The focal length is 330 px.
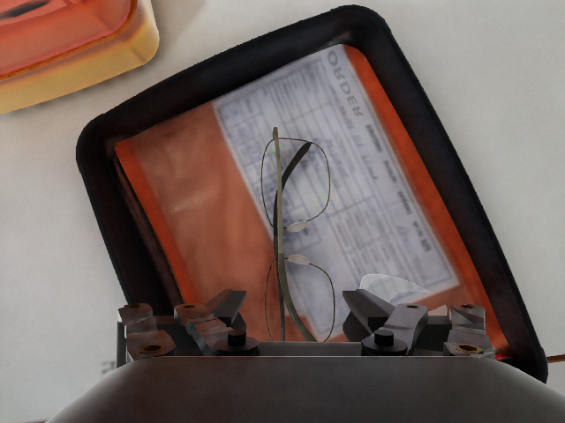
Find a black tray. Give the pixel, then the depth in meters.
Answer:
(390, 68), 0.180 meters

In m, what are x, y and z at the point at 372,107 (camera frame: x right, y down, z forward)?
(0.055, -0.064, 0.201)

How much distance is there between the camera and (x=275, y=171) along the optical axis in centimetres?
20.7

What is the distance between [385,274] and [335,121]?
0.10 meters

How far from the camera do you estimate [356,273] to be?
19.9cm

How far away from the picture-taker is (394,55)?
0.17 metres

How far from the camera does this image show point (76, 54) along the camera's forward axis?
0.18 meters

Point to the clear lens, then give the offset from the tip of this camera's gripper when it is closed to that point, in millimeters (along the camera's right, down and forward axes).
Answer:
(378, 287), offset (51, -8, 14)

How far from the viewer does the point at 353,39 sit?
0.627 ft

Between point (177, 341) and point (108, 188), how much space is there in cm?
11.3

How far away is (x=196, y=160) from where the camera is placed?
0.21 meters

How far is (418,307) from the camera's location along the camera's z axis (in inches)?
4.63

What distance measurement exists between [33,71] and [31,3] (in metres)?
0.05

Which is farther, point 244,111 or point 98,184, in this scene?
point 244,111

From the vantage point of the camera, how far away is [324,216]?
204mm

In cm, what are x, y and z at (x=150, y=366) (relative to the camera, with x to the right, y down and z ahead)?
(-2.3, 2.7, 5.8)

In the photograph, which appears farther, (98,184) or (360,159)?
(360,159)

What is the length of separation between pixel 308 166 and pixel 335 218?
3.7 cm
